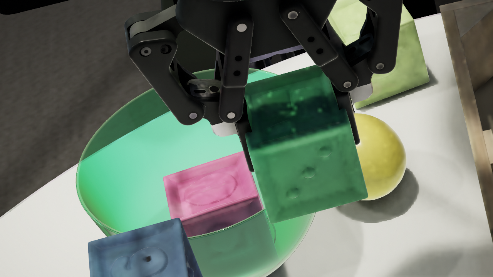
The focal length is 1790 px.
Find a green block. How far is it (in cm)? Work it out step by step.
Pixel: (309, 162)
Edge pixels: (281, 74), (319, 211)
Apparent span = √((319 - 281)² + (211 - 74)²) = 142 px
True span ≈ 7.5 cm
Depth = focal length · true span / apparent span = 1790 · 7.5 / 142 = 94.5 cm
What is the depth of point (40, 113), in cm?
253.5
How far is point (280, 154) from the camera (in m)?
0.910
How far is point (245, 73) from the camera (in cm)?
88.0
